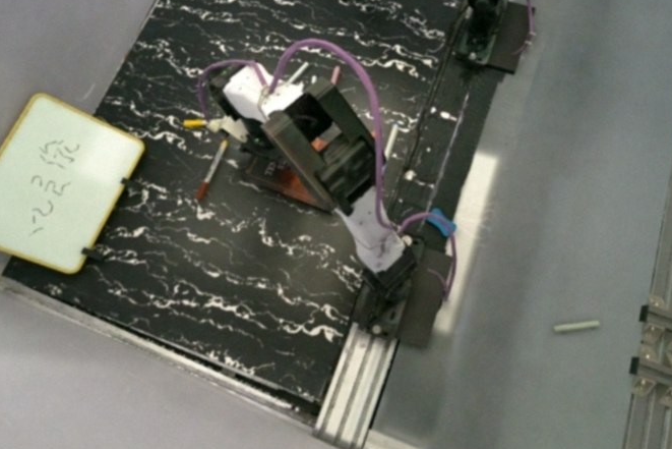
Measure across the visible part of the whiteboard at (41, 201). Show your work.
Physical size ≈ 30.2 cm
Edges: (13, 254), (88, 114)
Size in pixels = √((88 - 13)² + (254 - 114)²) = 159 px
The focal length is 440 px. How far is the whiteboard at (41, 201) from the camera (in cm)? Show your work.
Distance = focal length · physical size / size in pixels = 440 · 30.2 / 159 = 83.6 cm
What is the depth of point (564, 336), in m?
0.801
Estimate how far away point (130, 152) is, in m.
0.919
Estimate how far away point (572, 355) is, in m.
0.790
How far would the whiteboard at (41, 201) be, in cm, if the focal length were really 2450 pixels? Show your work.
Distance = focal length · physical size / size in pixels = 2450 · 30.2 / 159 = 465.3 cm
